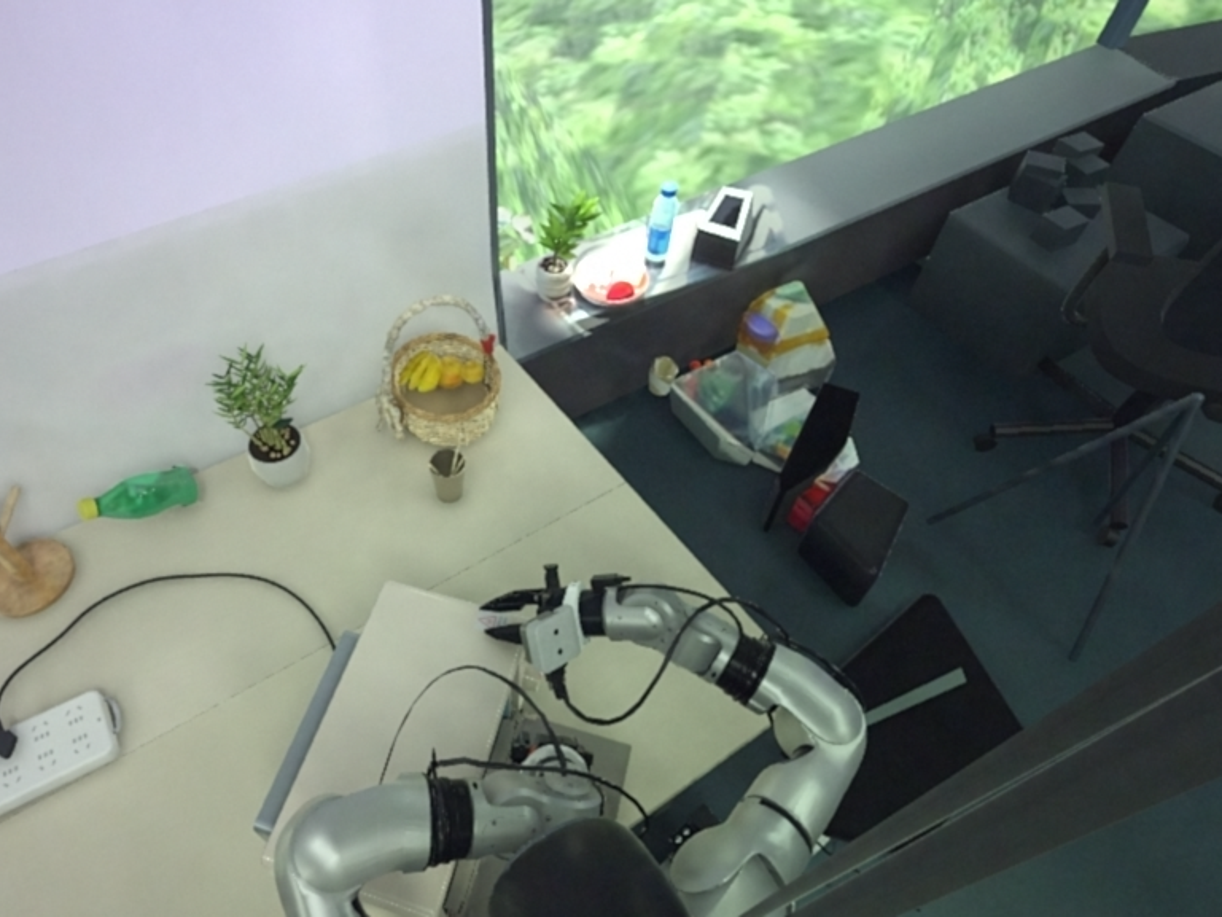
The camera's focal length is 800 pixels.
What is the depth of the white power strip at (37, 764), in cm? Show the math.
True span ≈ 9.2 cm
Edge pixels: (18, 724), (50, 791)
Span in pixels = √((50 - 18)² + (791 - 724)²) = 74 px
Distance from the camera = focal length × true span / span in pixels = 800 × 9.2 / 74 = 99.5 cm
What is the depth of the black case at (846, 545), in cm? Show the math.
True span ≈ 26.9 cm
Edge pixels: (823, 580), (885, 487)
Span in pixels = √((885 - 823)² + (580 - 487)²) = 112 px
Distance from the camera = focal length × true span / span in pixels = 800 × 26.9 / 112 = 192.1 cm
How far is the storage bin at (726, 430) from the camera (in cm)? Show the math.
True span ≈ 26.6 cm
Edge pixels: (686, 424), (752, 361)
Span in pixels = √((752 - 686)² + (424 - 361)²) = 91 px
Distance from the camera = focal length × true span / span in pixels = 800 × 26.6 / 91 = 233.8 cm
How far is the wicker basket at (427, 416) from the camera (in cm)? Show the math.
True span ≈ 17.9 cm
Edge pixels: (383, 363), (500, 376)
Span in pixels = √((500 - 383)² + (376 - 363)²) = 118 px
Distance from the camera = focal length × true span / span in pixels = 800 × 17.9 / 118 = 121.4 cm
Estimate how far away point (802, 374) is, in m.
2.292
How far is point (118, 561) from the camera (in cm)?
114.0
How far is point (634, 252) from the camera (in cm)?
222.5
